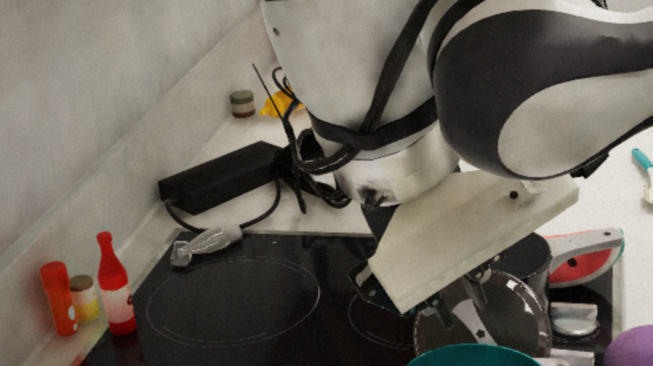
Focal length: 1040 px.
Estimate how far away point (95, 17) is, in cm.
115.0
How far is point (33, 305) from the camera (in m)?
1.01
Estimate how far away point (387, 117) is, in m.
0.62
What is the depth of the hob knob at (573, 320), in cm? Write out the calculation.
Real span ≈ 3.0 cm
Edge pixels: (573, 303), (573, 336)
Span in pixels = 336 − 303 = 33 px
Distance from the camera = focal length × real span ÷ span in pixels = 1040 × 3.0 ÷ 33 = 94.5 cm
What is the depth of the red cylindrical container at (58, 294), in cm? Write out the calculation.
Real span ≈ 7.8 cm
Edge pixels: (51, 262), (69, 336)
Span in pixels = √((69 − 51)² + (336 − 262)²) = 76 px
Distance from the camera = focal length × real span ÷ span in pixels = 1040 × 7.8 ÷ 76 = 106.7 cm
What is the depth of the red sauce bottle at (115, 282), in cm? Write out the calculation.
Real span ≈ 2.7 cm
Edge pixels: (99, 286), (127, 280)
Span in pixels = √((127 − 99)² + (286 − 280)²) = 29 px
Distance from the camera = focal length × real span ÷ span in pixels = 1040 × 2.7 ÷ 29 = 96.8 cm
